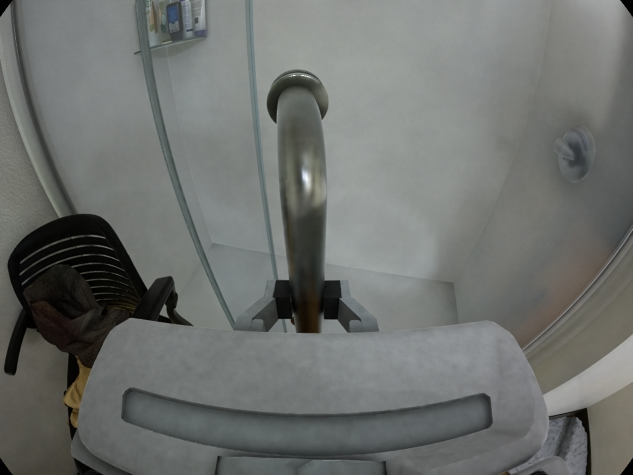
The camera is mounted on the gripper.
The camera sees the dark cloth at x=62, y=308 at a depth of 437 millimeters.
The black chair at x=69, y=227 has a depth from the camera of 453 millimeters.
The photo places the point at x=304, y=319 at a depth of 146 millimeters.
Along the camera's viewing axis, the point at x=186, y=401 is 77 millimeters out.
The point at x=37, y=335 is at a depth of 476 millimeters.
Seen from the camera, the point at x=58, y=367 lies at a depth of 540 millimeters.
